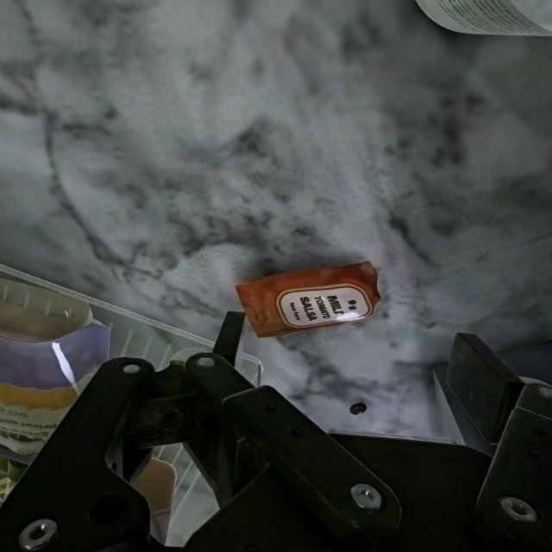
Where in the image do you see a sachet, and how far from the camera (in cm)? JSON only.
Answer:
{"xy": [274, 299], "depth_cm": 19.1}

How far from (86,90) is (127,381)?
11.3cm

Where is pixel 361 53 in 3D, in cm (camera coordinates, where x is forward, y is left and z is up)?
(14.8, -3.0, 7.8)

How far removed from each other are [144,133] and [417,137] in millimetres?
105

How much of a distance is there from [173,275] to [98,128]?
0.226ft

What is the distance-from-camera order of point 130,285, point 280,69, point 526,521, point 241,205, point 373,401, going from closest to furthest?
point 526,521
point 280,69
point 241,205
point 130,285
point 373,401

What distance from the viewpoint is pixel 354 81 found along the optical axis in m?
0.152

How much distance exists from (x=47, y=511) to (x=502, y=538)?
0.236 feet

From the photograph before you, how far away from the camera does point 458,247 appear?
185 millimetres

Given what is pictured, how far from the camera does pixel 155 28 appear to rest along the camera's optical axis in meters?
0.145

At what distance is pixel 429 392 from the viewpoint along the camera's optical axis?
23.0 centimetres

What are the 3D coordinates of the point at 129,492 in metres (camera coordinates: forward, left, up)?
(0.071, 0.025, -0.037)

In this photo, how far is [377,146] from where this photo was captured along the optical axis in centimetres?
16.3

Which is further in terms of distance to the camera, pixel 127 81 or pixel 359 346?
pixel 359 346

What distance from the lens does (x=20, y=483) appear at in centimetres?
7.1

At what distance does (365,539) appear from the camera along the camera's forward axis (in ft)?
0.212

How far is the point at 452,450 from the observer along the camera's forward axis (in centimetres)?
9.2

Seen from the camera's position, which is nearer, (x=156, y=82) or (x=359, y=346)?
(x=156, y=82)
